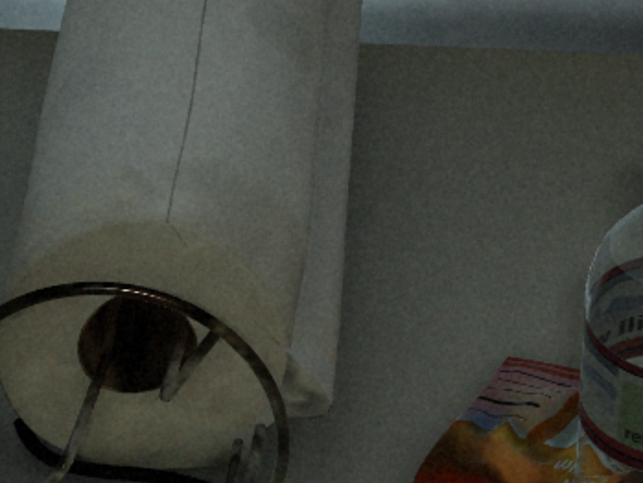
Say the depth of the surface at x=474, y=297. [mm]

1235 mm

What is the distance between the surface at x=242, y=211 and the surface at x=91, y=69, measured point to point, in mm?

107 mm

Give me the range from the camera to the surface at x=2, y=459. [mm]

1153 mm

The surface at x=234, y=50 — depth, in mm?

1189 mm

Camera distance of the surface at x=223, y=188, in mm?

1119 mm

